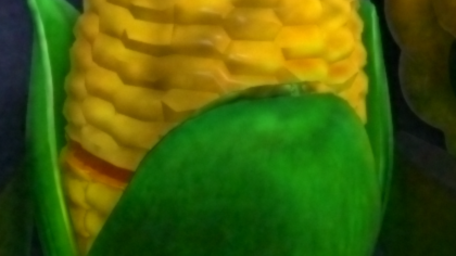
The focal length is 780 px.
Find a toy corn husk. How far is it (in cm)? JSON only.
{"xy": [228, 255], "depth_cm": 7.3}
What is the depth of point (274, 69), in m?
0.082
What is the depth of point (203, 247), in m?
0.073
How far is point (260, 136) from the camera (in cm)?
6.8
